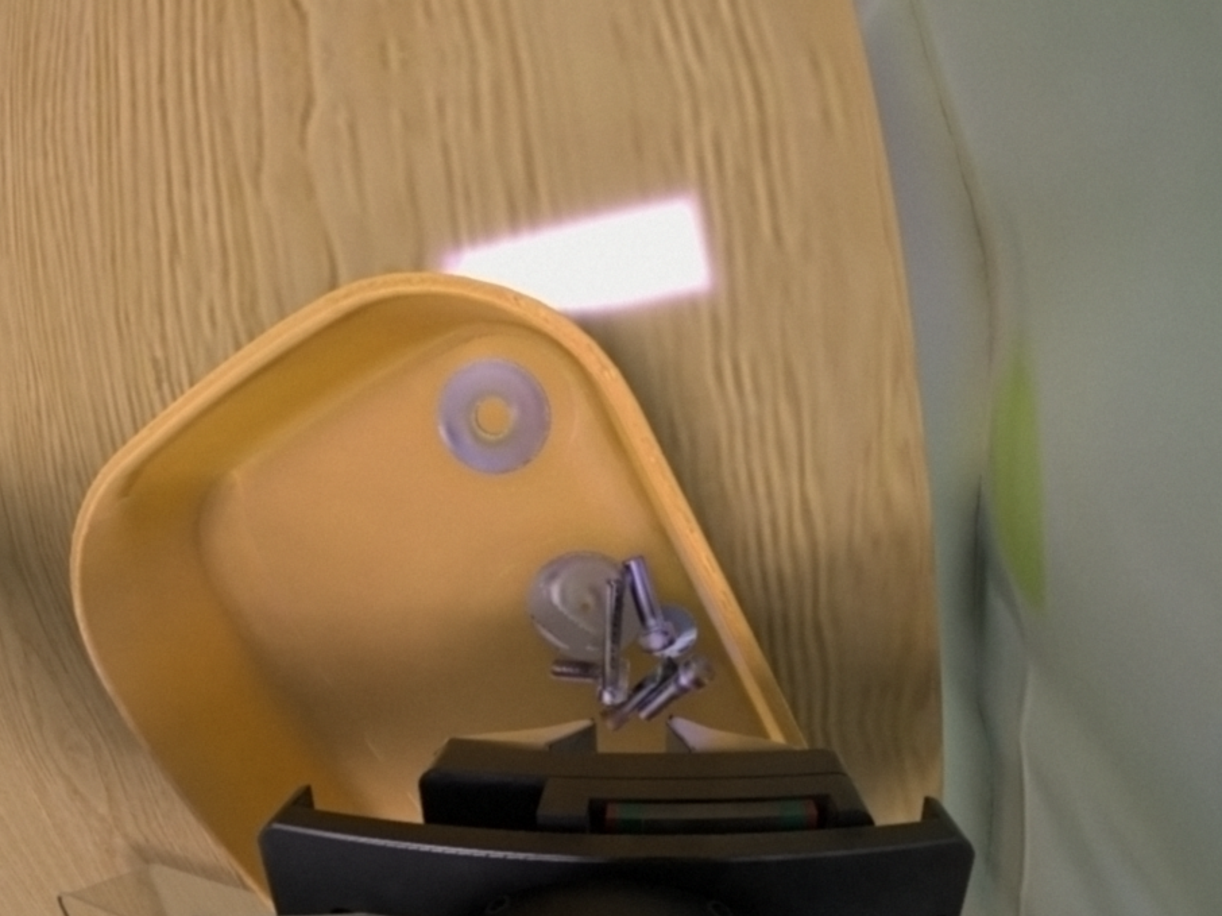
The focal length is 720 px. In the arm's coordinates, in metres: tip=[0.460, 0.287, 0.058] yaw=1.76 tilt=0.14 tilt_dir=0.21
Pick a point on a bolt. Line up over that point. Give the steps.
Bolt: at (611, 695)
Going straight down, the gripper lands at: (632, 699)
Gap right in the image ≈ -0.006 m
Gap up in the image ≈ 0.006 m
Image right, in the arm's axes = (cos(yaw), sin(yaw)) = (cos(1.76), sin(1.76)) = (-0.188, 0.982)
Image up, in the arm's axes = (-sin(yaw), cos(yaw)) = (-0.982, -0.188)
Move = gap right × image right + gap up × image up = -0.006 × (-0.188, 0.982) + 0.006 × (-0.982, -0.188) = (-0.005, -0.007) m
Target = tip + move = (0.460, 0.287) + (-0.005, -0.007) = (0.455, 0.280) m
Length of the move = √((-0.005)² + (-0.007)²) = 0.009 m
Lined up to begin with (within 0.02 m)? 0.009 < 0.02, so yes
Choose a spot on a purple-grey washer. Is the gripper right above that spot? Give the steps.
Purple-grey washer: at (452, 412)
Going straight down, the gripper lands at: (632, 699)
Gap right in the image ≈ -0.049 m
Gap up in the image ≈ 0.085 m
Image right, in the arm's axes = (cos(yaw), sin(yaw)) = (cos(1.76), sin(1.76)) = (-0.188, 0.982)
Image up, in the arm's axes = (-sin(yaw), cos(yaw)) = (-0.982, -0.188)
Move = gap right × image right + gap up × image up = -0.049 × (-0.188, 0.982) + 0.085 × (-0.982, -0.188) = (-0.074, -0.064) m
Target = tip + move = (0.460, 0.287) + (-0.074, -0.064) = (0.386, 0.223) m
Length of the move = √((-0.074)² + (-0.064)²) = 0.098 m
Lined up (within 0.02 m)? 0.098 ≥ 0.02, so no
